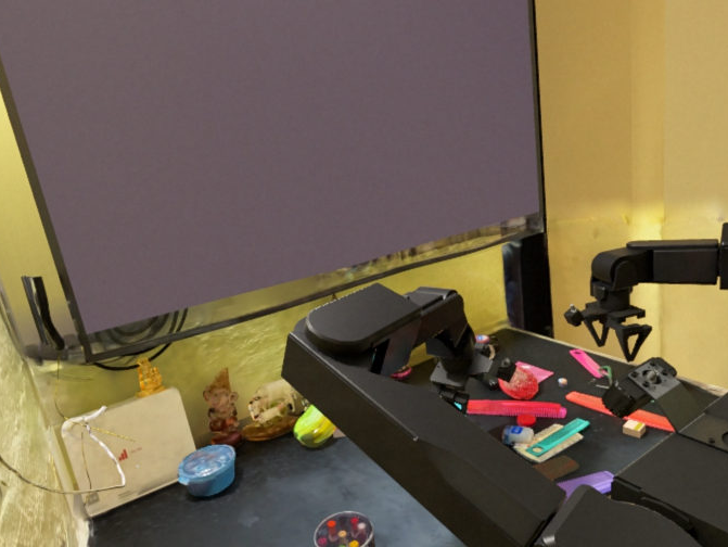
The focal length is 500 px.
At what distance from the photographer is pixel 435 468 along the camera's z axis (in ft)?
1.52

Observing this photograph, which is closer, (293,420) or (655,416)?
(655,416)

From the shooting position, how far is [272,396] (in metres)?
1.05

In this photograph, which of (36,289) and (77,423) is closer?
(36,289)

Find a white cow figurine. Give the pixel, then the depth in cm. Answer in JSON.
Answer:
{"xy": [270, 414], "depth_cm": 103.8}

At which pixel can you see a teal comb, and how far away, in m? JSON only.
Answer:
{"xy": [546, 443], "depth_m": 0.878}

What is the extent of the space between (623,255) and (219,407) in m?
0.84

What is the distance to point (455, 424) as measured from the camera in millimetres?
500

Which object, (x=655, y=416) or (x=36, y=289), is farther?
(x=655, y=416)

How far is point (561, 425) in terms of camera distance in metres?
0.93

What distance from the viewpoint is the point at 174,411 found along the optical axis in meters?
0.94

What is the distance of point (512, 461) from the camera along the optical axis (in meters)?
0.47

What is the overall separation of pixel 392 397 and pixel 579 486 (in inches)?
7.44

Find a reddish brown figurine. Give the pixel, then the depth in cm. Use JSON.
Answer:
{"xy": [227, 436], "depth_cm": 103.2}

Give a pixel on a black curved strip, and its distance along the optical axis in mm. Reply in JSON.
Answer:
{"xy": [41, 296], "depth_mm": 760}

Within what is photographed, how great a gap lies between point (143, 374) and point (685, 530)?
83.2cm

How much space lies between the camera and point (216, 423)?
39.55 inches

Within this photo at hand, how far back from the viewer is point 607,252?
994mm

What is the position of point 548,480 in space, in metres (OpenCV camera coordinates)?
(0.170, 0.191, 0.460)

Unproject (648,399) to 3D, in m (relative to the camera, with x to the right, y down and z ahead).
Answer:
(0.323, 0.144, 0.567)

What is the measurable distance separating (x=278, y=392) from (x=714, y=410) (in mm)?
770
